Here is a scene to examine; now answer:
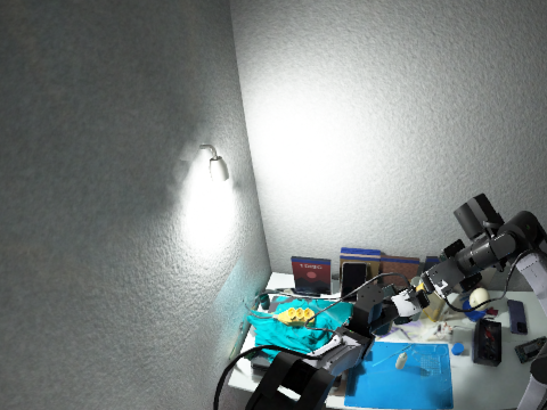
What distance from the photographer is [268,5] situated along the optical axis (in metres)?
0.60

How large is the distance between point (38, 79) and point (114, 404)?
0.51 metres

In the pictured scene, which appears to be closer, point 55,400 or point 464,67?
point 55,400

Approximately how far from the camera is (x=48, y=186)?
0.28 meters

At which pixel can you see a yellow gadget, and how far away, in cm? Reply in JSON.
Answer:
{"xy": [290, 319], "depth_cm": 73.9}

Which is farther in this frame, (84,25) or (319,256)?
(319,256)

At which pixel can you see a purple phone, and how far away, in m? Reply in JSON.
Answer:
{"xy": [515, 324], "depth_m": 0.651}

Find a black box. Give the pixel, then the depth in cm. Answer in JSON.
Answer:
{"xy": [487, 354], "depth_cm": 60.0}

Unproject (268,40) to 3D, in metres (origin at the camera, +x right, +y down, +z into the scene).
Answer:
(-0.020, -0.433, 0.654)

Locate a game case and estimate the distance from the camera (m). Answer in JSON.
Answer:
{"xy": [320, 281], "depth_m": 0.944}

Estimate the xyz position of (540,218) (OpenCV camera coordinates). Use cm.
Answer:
(85.0, 2.3, 60.8)

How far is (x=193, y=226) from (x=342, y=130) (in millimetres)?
455

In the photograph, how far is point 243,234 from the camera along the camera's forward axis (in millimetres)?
848

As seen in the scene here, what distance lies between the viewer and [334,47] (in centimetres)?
61.3

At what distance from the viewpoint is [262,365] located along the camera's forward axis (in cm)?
70.2

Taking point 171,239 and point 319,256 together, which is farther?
point 319,256

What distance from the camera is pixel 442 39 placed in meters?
0.51

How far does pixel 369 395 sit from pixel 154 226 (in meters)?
0.70

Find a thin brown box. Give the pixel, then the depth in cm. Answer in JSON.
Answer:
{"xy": [372, 265], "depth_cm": 87.7}

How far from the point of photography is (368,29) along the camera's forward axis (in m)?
0.56

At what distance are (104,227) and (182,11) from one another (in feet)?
1.46

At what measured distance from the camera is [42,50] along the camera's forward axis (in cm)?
23.3
